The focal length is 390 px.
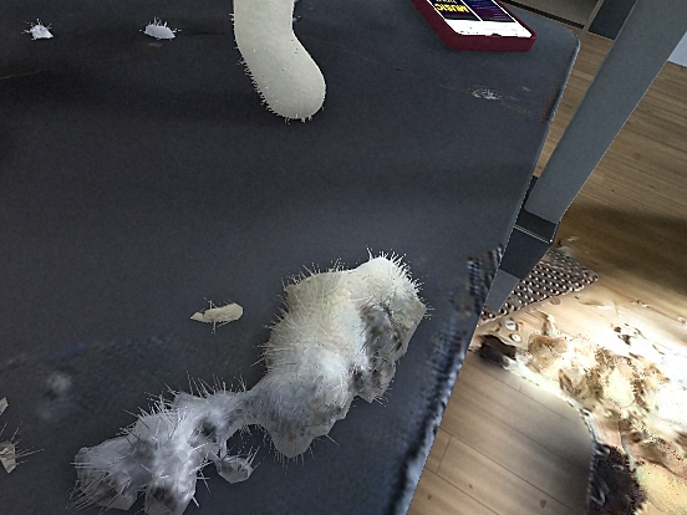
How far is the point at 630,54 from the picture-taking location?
0.16 meters

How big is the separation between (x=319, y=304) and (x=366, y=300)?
18mm

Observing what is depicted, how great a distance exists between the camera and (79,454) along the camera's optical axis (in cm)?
11.0

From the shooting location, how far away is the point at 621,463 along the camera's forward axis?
0.77m

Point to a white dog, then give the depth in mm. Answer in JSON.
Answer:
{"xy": [254, 1], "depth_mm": 188}

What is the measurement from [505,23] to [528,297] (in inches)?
32.06

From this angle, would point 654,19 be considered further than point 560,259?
No

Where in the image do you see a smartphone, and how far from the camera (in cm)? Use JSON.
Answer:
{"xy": [454, 15], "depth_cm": 33.4}

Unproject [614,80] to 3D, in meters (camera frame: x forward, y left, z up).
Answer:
(0.173, -0.122, 0.079)

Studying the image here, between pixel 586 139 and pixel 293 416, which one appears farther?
pixel 586 139

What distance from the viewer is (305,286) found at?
0.15 m

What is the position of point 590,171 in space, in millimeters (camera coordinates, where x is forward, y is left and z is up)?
(203, -131, 45)

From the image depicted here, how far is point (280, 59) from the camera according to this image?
0.20m

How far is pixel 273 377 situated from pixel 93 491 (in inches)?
2.10

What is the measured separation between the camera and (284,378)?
0.12 metres

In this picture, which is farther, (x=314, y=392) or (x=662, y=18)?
(x=662, y=18)

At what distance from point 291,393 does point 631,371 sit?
40.54 inches

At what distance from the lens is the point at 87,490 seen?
0.10 m

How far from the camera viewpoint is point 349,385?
12.7 centimetres
